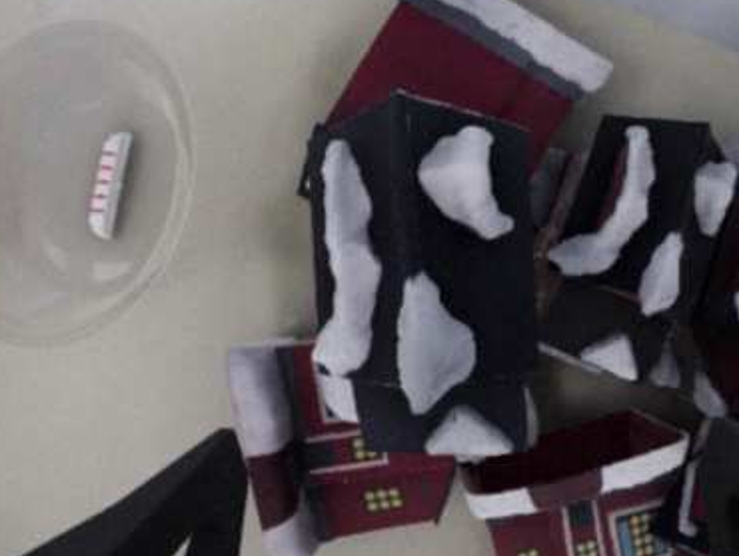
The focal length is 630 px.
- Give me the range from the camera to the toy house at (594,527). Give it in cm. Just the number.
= 22.6
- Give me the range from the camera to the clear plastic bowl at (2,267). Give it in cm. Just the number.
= 28.2
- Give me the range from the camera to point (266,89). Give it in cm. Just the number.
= 29.7
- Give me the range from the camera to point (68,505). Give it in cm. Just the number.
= 30.2
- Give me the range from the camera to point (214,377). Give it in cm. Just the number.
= 29.6
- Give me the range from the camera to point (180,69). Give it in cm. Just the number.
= 30.2
